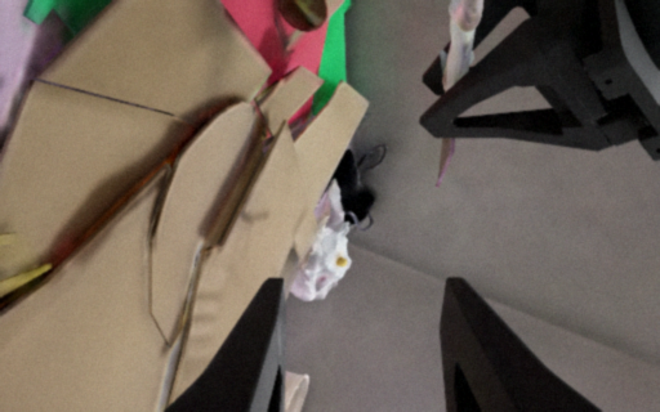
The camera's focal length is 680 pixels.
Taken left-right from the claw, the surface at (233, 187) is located 7.2 cm left.
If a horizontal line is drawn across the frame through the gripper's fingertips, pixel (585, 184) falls above it.
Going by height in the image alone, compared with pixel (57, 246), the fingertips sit lower.
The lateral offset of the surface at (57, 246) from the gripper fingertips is 13.1 cm left.
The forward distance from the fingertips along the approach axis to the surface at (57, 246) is 14.8 cm.
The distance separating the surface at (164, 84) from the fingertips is 23.9 cm.
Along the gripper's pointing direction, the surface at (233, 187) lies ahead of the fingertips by 29.0 cm.
